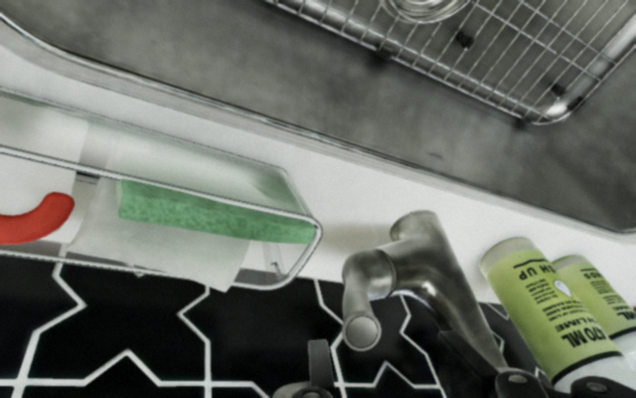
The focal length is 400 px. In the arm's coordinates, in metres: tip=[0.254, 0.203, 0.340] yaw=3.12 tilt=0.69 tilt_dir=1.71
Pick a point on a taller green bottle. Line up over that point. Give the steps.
Taller green bottle: pixel (543, 296)
Spot straight below the gripper: (273, 33)
Error right in the image ~ 0.204 m
Error up in the image ~ -0.162 m
Image right, in the arm's axes = (cos(yaw), sin(yaw)) = (cos(3.12), sin(3.12)) = (-1.000, 0.022)
Image up, in the arm's axes = (-sin(yaw), cos(yaw)) = (-0.022, -1.000)
Move = error right * image right + error up * image up = 0.204 * (-1.000, 0.022) + (-0.162) * (-0.022, -1.000) = (-0.200, 0.166) m
Target = tip + move = (0.254, 0.203) + (-0.200, 0.166) = (0.054, 0.369) m
Length of the move = sqrt((-0.200)**2 + 0.166**2) = 0.260 m
Lined up to begin with (within 0.02 m)? 0.260 >= 0.02, so no
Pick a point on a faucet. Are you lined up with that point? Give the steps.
Faucet: pixel (420, 261)
Spot straight below the gripper: (273, 33)
Error right in the image ~ 0.077 m
Error up in the image ~ -0.091 m
Image right, in the arm's axes = (cos(yaw), sin(yaw)) = (cos(3.12), sin(3.12)) = (-1.000, 0.022)
Image up, in the arm's axes = (-sin(yaw), cos(yaw)) = (-0.022, -1.000)
Move = error right * image right + error up * image up = 0.077 * (-1.000, 0.022) + (-0.091) * (-0.022, -1.000) = (-0.075, 0.093) m
Target = tip + move = (0.254, 0.203) + (-0.075, 0.093) = (0.179, 0.296) m
Length of the move = sqrt((-0.075)**2 + 0.093**2) = 0.119 m
Lined up (within 0.02 m)? 0.119 >= 0.02, so no
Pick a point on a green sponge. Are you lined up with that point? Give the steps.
Green sponge: pixel (146, 198)
Spot straight below the gripper: (273, 33)
Error right in the image ~ -0.090 m
Error up in the image ~ 0.025 m, after correcting for the viewing angle (in raw pixels, the point is below the landing spot)
Image right, in the arm's axes = (cos(yaw), sin(yaw)) = (cos(3.12), sin(3.12)) = (-1.000, 0.022)
Image up, in the arm's axes = (-sin(yaw), cos(yaw)) = (-0.022, -1.000)
Move = error right * image right + error up * image up = -0.090 * (-1.000, 0.022) + 0.025 * (-0.022, -1.000) = (0.089, -0.027) m
Target = tip + move = (0.254, 0.203) + (0.089, -0.027) = (0.343, 0.176) m
Length of the move = sqrt(0.089**2 + (-0.027)**2) = 0.093 m
Lined up (within 0.02 m)? 0.093 >= 0.02, so no
